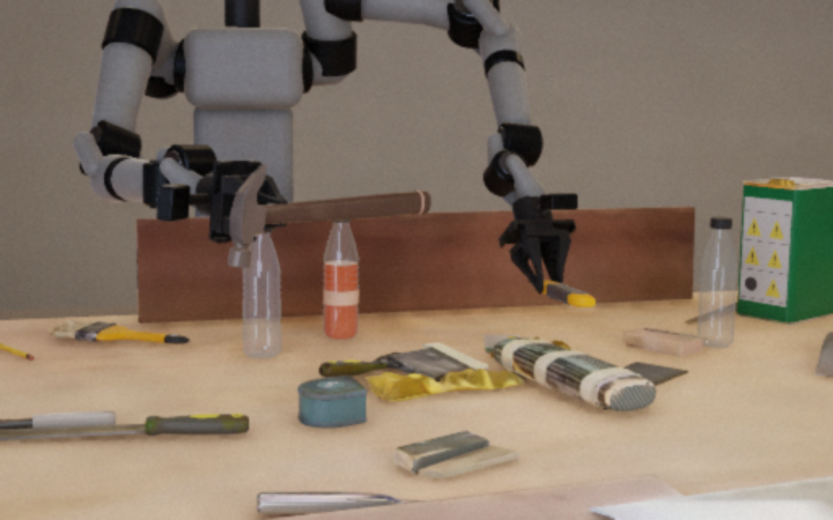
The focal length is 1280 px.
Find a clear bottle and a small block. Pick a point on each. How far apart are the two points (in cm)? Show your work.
Clear bottle: at (257, 281), depth ≈ 185.0 cm
Small block: at (671, 338), depth ≈ 194.4 cm
Gap across the image ≈ 62.0 cm
Depth gap = 194.4 − 185.0 = 9.4 cm
Straight-line distance = √(gap across the image² + depth gap²) = √(62.0² + 9.4²) = 62.7 cm
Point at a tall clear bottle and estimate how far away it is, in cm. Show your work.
Pixel: (715, 303)
Edges: (714, 347), (721, 229)
Size in pixels = √((721 − 714)² + (347 − 229)²) = 118 px
True size ≈ 18.2 cm
Depth = focal length × true size ÷ size in pixels = 1280 × 18.2 ÷ 118 = 197.4 cm
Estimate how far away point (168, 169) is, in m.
1.64
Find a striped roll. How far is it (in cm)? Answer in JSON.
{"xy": [560, 366], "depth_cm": 168.8}
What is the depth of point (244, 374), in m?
1.78
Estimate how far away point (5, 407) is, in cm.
160.7
